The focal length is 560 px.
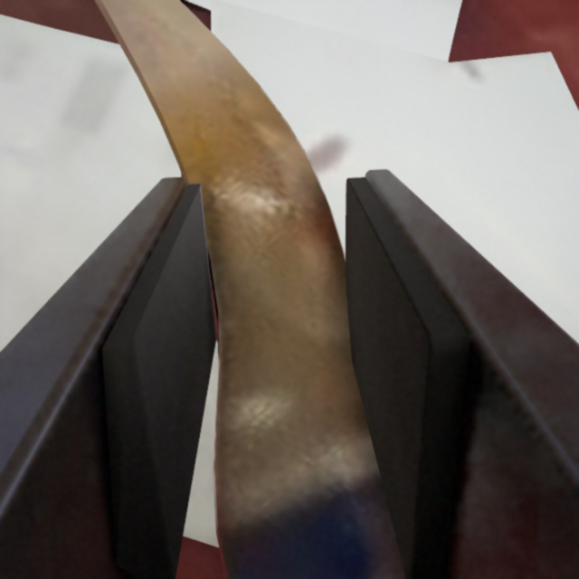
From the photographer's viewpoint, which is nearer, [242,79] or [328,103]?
[242,79]

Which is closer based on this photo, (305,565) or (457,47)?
(305,565)

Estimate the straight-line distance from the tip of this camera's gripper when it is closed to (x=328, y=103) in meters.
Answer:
0.11

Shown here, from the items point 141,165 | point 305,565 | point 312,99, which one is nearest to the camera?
point 305,565

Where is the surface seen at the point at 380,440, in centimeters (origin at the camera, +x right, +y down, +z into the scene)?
(1.1, 1.8, 6.7)

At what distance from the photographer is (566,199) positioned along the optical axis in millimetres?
190

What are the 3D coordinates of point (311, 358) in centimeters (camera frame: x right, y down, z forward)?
(0.4, 1.1, 9.1)

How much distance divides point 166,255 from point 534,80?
19.9 cm

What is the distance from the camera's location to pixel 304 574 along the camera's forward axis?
0.08 metres

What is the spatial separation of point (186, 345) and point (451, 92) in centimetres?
17.0

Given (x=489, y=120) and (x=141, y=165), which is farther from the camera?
(x=489, y=120)

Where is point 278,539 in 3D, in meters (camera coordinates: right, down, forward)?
(-0.002, 0.036, 0.080)

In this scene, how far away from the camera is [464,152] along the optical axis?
19.2cm

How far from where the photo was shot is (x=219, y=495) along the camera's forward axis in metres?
0.08

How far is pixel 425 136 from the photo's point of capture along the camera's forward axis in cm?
19.2

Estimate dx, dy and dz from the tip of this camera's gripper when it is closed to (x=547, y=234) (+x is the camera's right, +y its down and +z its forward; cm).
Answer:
(8.6, -1.3, 8.8)

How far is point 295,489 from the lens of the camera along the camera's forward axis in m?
0.08

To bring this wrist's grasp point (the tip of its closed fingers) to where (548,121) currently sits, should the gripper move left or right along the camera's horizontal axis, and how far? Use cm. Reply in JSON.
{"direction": "right", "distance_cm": 9.6}

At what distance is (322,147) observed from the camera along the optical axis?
18.3 cm

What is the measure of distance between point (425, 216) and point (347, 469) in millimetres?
40

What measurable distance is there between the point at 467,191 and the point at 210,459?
117 mm

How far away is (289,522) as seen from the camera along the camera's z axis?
81 millimetres

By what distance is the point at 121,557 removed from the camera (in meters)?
0.04

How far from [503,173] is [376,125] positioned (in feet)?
0.15

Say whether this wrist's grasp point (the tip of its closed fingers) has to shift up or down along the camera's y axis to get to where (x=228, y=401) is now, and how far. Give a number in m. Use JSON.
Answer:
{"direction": "down", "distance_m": 0.022}

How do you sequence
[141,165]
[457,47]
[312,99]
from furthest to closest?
[457,47]
[312,99]
[141,165]
